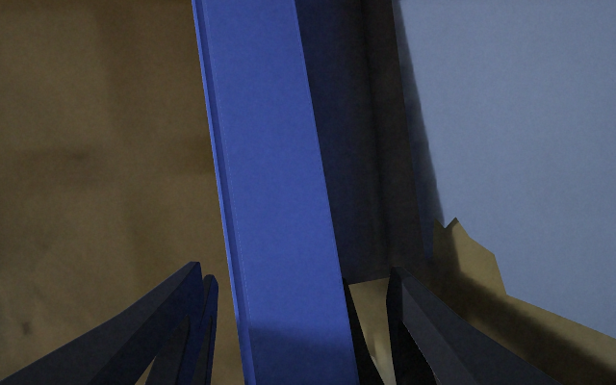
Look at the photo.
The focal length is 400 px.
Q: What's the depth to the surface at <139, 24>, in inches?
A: About 17.2 inches
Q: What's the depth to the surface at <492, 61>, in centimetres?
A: About 8.8 centimetres
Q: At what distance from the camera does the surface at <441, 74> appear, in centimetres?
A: About 10.9 centimetres
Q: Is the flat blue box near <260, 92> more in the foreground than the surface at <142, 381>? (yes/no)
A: Yes
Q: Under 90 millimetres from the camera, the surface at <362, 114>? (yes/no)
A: No
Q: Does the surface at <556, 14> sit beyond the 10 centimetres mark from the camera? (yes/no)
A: No
